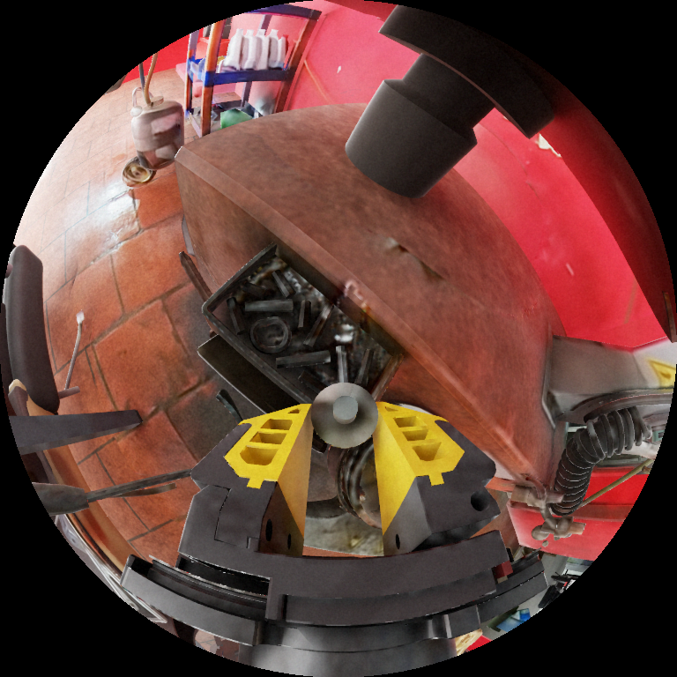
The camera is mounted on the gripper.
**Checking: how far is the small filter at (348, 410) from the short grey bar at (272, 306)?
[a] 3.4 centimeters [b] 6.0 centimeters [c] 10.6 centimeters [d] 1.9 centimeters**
[c] 10.6 centimeters

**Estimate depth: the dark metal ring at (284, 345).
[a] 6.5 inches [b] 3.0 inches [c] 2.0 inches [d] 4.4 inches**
[a] 6.5 inches

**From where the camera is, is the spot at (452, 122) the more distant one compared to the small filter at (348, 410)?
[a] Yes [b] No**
[a] Yes

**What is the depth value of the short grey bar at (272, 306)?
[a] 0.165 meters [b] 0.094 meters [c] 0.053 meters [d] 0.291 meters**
[a] 0.165 meters

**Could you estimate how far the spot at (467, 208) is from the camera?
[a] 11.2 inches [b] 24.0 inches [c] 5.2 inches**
[a] 11.2 inches

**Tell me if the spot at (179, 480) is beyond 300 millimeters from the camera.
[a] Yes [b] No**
[a] Yes

